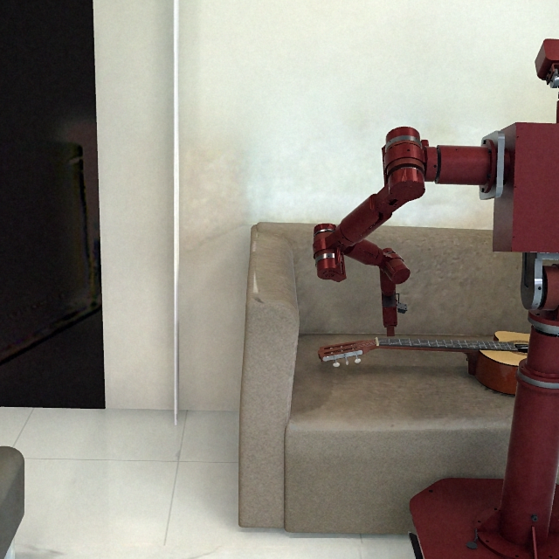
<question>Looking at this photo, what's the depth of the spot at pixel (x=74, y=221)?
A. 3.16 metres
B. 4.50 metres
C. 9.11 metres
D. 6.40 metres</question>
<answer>A. 3.16 metres</answer>
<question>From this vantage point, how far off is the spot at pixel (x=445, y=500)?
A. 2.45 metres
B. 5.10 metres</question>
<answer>A. 2.45 metres</answer>
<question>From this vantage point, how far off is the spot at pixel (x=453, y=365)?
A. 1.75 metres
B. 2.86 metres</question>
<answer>B. 2.86 metres</answer>
